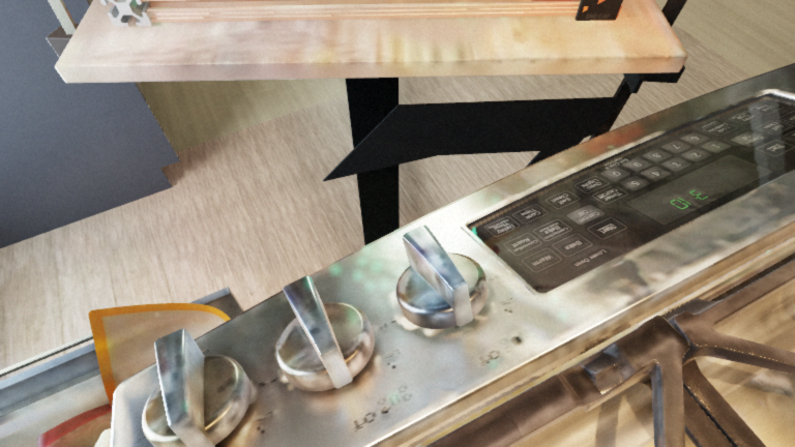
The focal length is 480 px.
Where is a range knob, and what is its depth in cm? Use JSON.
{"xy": [434, 282], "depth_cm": 25.7}
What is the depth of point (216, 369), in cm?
24.7
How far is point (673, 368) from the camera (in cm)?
22.1
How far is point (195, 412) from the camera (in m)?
0.217
